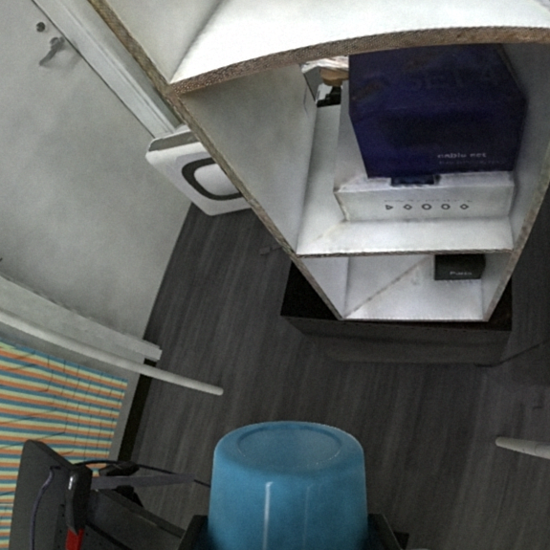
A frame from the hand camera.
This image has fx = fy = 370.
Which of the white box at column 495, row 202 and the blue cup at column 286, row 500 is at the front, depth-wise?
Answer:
The blue cup
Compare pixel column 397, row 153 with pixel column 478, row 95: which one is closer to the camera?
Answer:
Pixel column 478, row 95
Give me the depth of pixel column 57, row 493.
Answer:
0.382 m
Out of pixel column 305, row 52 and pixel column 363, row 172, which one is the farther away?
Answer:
Pixel column 363, row 172
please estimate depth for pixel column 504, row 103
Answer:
0.276 m
